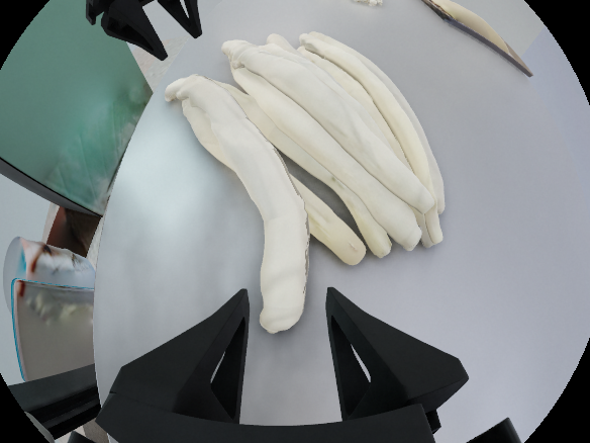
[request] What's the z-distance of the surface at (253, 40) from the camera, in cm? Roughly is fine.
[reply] 30 centimeters
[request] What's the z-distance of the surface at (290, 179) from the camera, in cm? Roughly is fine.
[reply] 18 centimeters
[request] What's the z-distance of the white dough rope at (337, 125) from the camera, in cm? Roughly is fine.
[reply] 18 centimeters
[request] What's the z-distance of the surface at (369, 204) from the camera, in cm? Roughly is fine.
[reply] 19 centimeters
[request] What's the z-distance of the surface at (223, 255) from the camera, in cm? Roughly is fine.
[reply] 20 centimeters
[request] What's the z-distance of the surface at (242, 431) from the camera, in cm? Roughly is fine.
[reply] 3 centimeters
